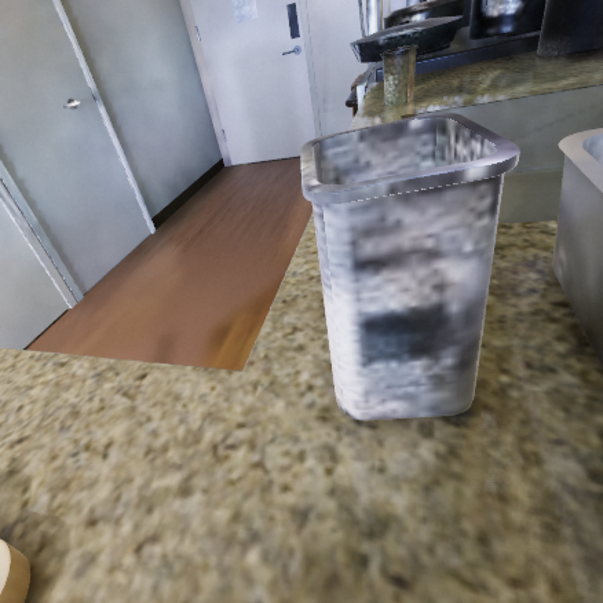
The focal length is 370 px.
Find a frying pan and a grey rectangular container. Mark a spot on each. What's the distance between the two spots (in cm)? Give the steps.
Frying pan: pixel (417, 32), depth ≈ 98.7 cm
Grey rectangular container: pixel (399, 273), depth ≈ 14.5 cm
Gap across the image ≈ 79.4 cm
Depth gap = 98.7 - 14.5 = 84.2 cm
Total distance = √(gap across the image² + depth gap²) = √(79.4² + 84.2²) = 115.7 cm
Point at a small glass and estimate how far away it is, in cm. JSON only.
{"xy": [401, 68], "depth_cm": 74.0}
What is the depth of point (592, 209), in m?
0.195
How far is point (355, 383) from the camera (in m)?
0.183
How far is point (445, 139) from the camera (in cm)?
17.3
